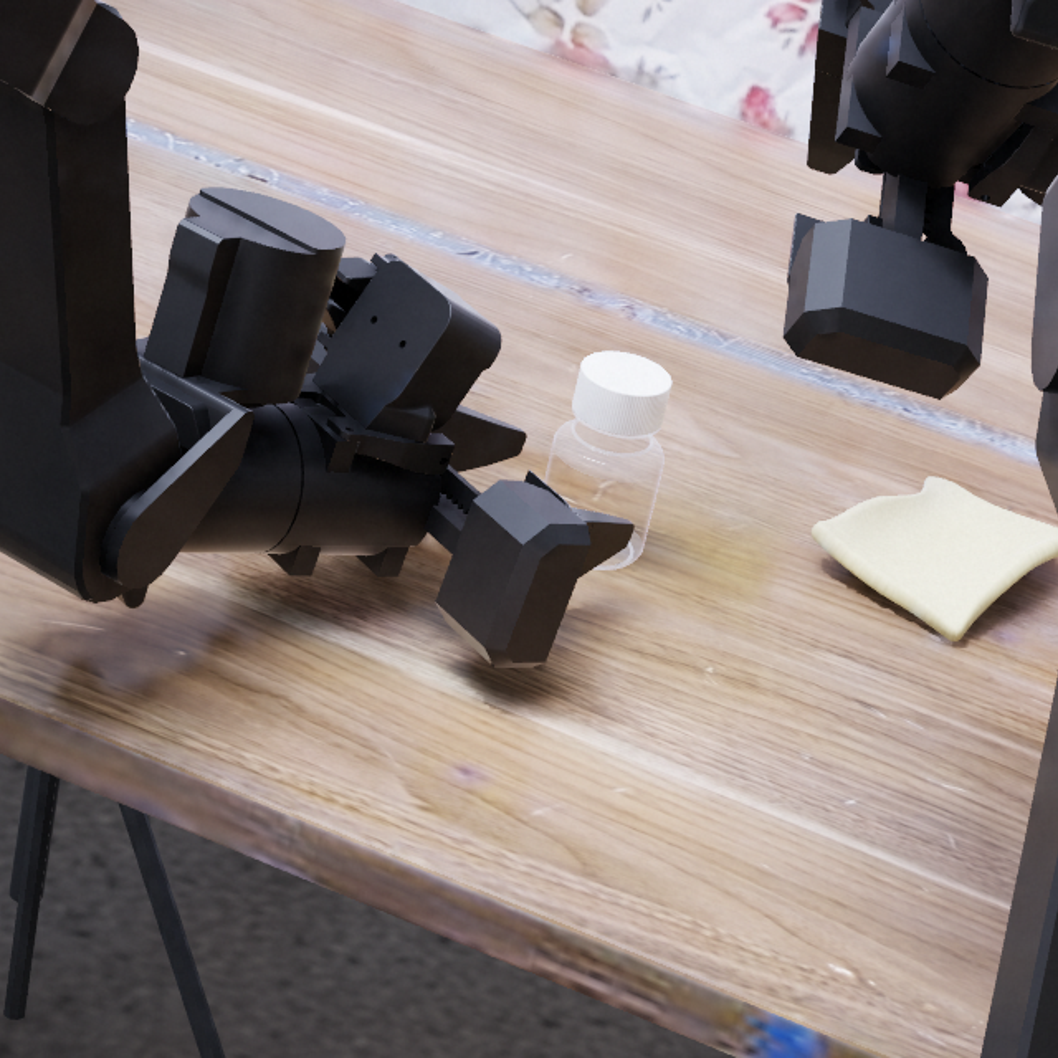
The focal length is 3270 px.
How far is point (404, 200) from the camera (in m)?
1.60
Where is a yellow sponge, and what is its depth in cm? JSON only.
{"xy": [941, 526], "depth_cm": 140.9}
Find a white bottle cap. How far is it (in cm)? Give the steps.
Location: (640, 407)
Endpoints: (577, 383), (667, 404)
Size in the image = √((667 − 577)² + (404 − 383)²) = 92 px
Real size ≈ 3.7 cm
Depth = focal length × real size ÷ size in the image = 3270 × 3.7 ÷ 92 = 131.5 cm
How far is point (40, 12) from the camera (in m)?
0.94
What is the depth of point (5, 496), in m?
1.11
